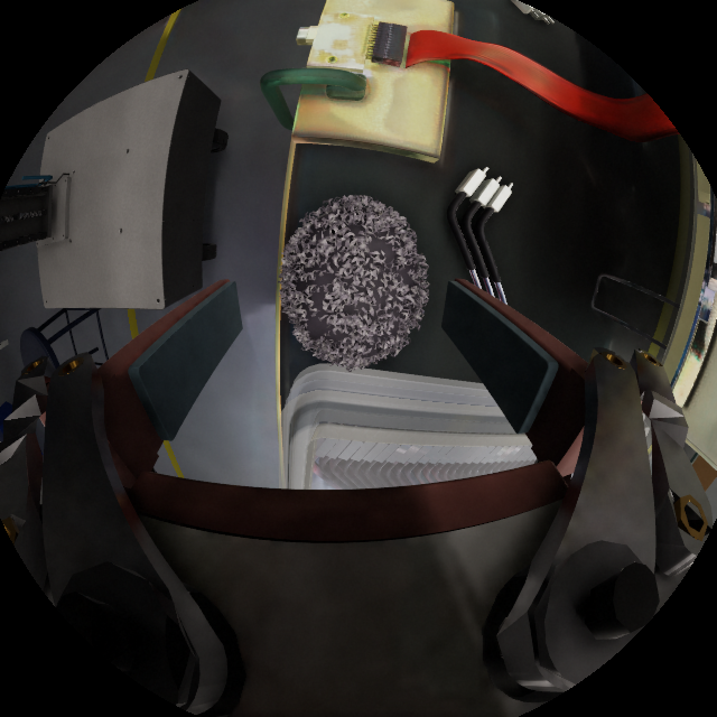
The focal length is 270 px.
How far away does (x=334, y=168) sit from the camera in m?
0.12

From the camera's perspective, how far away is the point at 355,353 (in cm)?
14.1

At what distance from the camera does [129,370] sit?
38 mm

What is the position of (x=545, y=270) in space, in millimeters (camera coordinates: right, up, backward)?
(132, 62, -152)

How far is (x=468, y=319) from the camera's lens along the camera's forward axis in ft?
0.26

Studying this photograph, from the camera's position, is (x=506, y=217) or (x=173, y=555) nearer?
(x=173, y=555)

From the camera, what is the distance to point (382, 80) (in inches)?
3.46

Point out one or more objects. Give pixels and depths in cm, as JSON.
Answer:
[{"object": "green clamp", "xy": [338, 87], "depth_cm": 8.7}, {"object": "scourer", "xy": [348, 252], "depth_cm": 11.1}, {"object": "red ribbon cable", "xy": [415, 57], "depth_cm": 7.7}, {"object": "black wire harness", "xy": [492, 206], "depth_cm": 12.3}]

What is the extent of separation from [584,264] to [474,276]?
110 millimetres

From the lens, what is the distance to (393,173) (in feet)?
0.41

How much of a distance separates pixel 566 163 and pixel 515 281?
0.10 m

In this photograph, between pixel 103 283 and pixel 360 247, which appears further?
pixel 103 283

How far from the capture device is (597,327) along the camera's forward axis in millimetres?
176

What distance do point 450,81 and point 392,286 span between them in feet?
0.47

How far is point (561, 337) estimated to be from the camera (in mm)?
178

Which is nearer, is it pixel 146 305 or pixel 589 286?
pixel 589 286

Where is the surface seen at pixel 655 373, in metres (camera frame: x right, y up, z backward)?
(0.060, -0.003, -0.030)

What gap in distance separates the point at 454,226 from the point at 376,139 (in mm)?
63
